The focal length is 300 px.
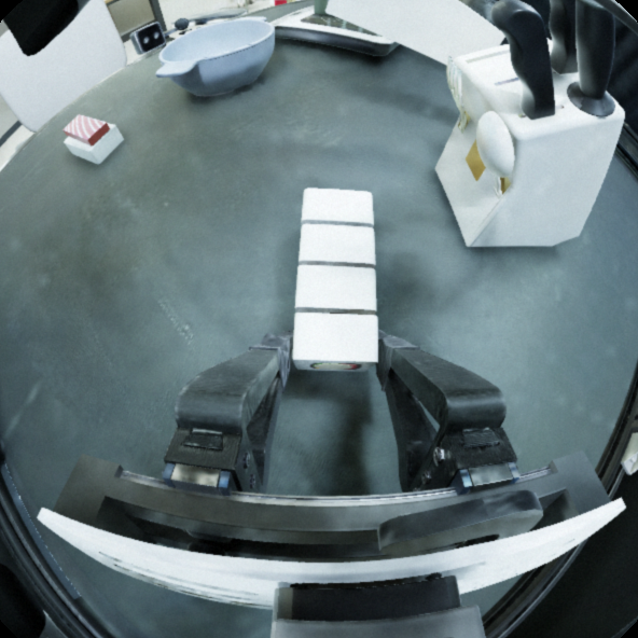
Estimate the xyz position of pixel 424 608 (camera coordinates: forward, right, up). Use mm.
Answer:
(26, 14, -40)

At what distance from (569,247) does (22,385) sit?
46.9 cm

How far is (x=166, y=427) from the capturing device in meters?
0.15

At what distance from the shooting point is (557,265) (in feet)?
0.61

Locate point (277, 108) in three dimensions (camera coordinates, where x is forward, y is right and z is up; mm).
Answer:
(226, -38, 192)

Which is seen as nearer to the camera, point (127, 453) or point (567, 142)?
point (567, 142)

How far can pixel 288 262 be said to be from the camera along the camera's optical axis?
0.593ft

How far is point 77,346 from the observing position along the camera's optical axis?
0.16 meters

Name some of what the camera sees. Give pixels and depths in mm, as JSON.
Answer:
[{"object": "black handled knife", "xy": [537, 65], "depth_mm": 57}, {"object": "white block", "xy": [315, 207], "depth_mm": 148}, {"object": "blue-grey bowl", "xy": [239, 45], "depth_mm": 240}]

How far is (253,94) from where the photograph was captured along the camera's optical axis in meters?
0.23

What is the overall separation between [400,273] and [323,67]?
0.868 ft

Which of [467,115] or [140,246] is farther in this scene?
[140,246]

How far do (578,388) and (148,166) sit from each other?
15.18 inches

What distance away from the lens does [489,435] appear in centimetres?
6.9

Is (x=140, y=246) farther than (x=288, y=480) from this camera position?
Yes

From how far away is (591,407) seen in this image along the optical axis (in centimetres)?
15.5

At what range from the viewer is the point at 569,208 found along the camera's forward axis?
0.439ft

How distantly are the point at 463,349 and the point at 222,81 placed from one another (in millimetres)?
301
